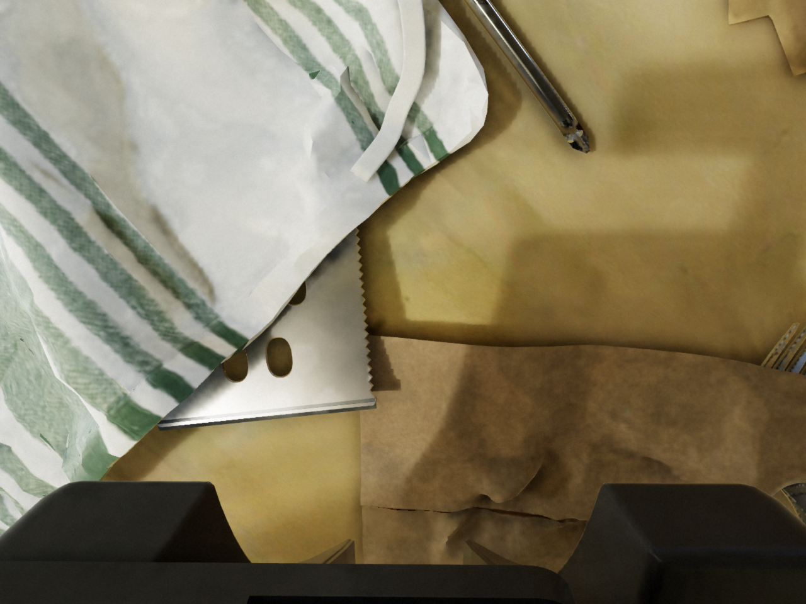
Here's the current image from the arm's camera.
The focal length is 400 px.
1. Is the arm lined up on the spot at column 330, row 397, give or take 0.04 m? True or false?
False
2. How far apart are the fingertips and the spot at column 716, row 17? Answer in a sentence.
The spot at column 716, row 17 lies roughly 0.214 m from the fingertips.
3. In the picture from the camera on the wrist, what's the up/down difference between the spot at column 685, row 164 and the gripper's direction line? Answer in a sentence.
In the wrist camera image, the vertical offset of the spot at column 685, row 164 from the gripper's pointing line is 0.131 m up.
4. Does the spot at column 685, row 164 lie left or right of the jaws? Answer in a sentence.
For alignment with the spot at column 685, row 164, the direction of travel is right.
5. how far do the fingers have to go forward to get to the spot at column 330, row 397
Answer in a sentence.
Looking down the gripper's axis, the fingertips are behind the spot at column 330, row 397 by 0.018 m.
